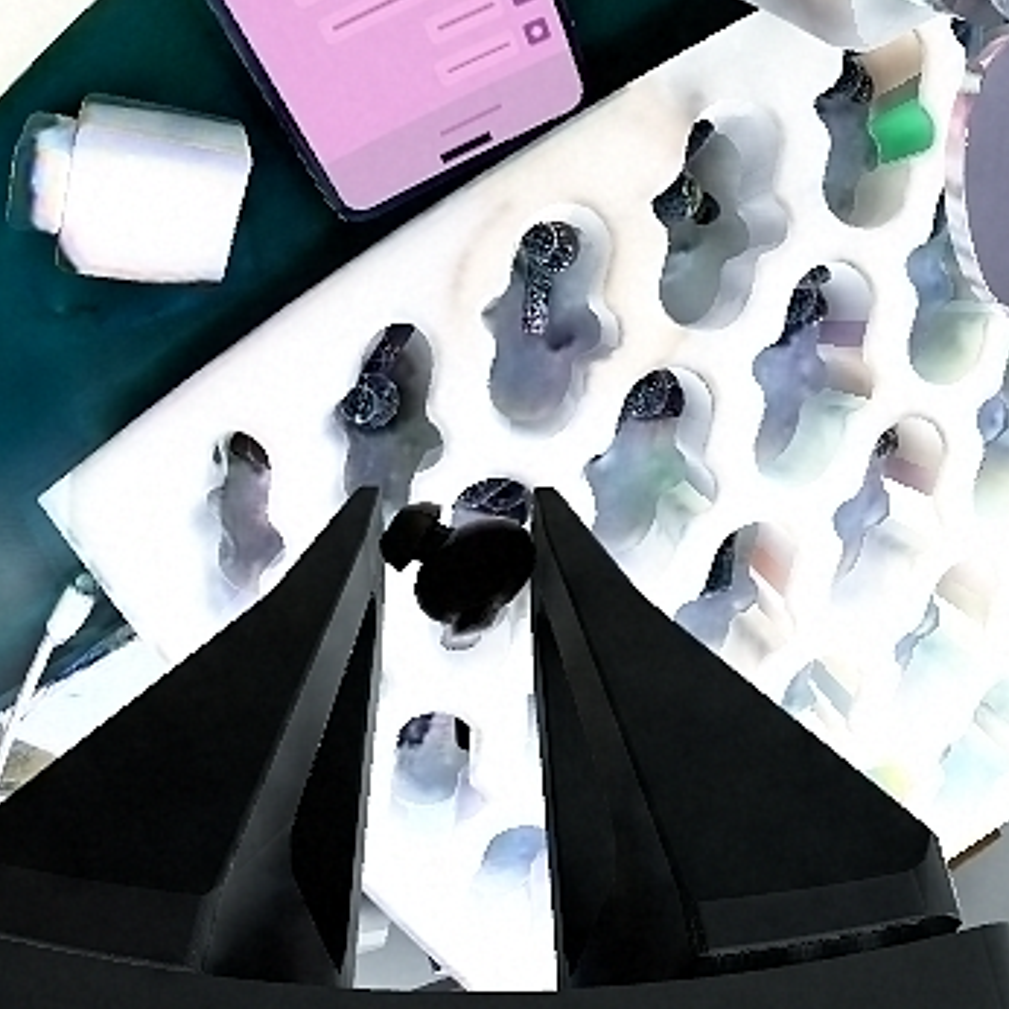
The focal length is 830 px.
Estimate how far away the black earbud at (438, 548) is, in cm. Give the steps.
Real size ≈ 1.9 cm
Edges: (396, 514), (506, 605)
Size in pixels = √((506 − 396)² + (605 − 514)²) = 143 px
Depth = focal length × real size ÷ size in pixels = 830 × 1.9 ÷ 143 = 11.0 cm
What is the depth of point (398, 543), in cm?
10.9
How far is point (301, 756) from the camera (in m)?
0.07
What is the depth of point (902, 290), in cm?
18.3
